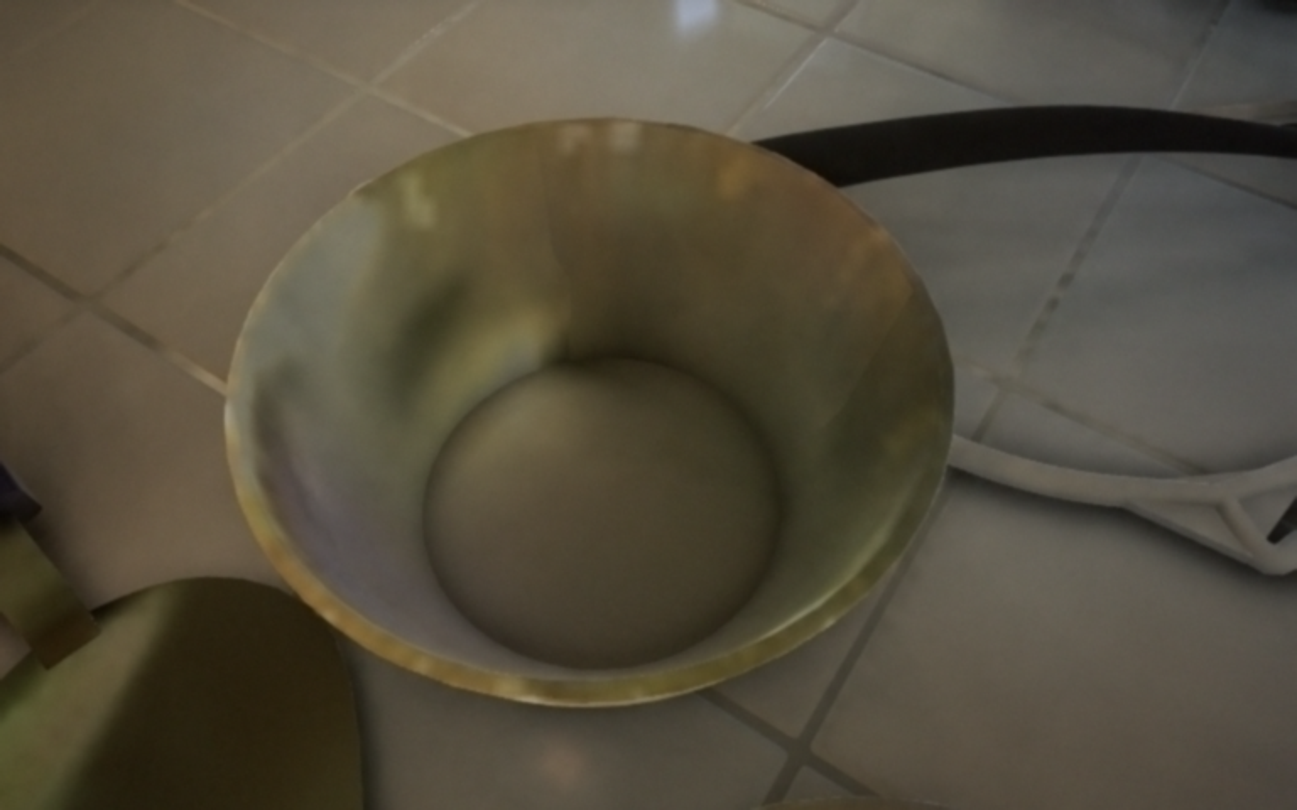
**I'm about to grab the small bowl at [468, 326]. How wide is it?
[1] 49 mm
[2] 96 mm
[3] 135 mm
[4] 69 mm**
3

